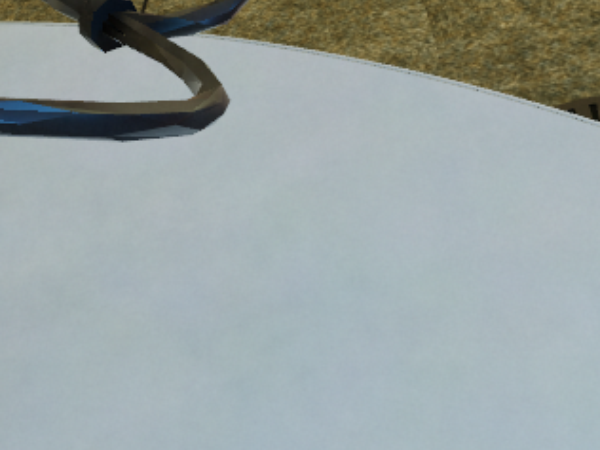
For my depth test, please say which of point (95, 14) and point (44, 93) is the farther object.
Answer: point (44, 93)
How much is the distance from point (95, 14) to point (44, 93), in cm? Digits only.
Answer: 23.0
How much distance separates the camera from point (65, 443), in cm? Digits only.
Answer: 34.1
From the camera, how far is point (414, 340), in cm? Digits only.
Answer: 33.8
